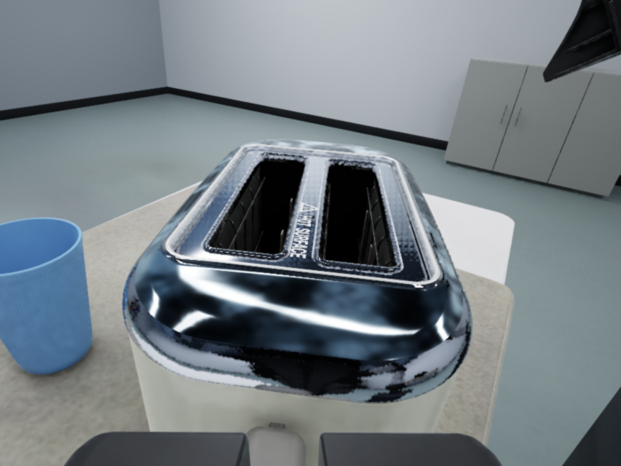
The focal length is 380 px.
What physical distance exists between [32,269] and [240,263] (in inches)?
7.02

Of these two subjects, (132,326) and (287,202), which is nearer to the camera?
(132,326)

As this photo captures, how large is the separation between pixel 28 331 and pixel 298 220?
22.4 centimetres

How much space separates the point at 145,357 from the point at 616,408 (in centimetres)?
63.8

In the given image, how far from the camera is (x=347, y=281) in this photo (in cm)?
15.5

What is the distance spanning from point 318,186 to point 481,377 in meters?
0.237

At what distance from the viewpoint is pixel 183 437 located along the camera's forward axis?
44 mm

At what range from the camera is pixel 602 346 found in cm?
155.4

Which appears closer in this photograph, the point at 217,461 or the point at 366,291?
the point at 217,461

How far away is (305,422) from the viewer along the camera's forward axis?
5.29 inches

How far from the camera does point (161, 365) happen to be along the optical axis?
13.0cm

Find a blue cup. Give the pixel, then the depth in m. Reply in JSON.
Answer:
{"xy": [21, 282], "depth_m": 0.244}

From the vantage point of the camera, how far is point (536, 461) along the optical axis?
1.111 m

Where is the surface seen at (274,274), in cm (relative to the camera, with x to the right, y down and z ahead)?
(-1.5, 1.7, 15.5)

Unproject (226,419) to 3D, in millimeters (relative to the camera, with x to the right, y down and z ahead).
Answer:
(-31, 68, 137)

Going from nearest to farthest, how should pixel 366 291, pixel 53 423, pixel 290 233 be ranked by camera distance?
1. pixel 366 291
2. pixel 290 233
3. pixel 53 423

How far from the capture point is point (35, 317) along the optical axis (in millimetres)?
264

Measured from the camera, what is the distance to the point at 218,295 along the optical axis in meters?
0.142
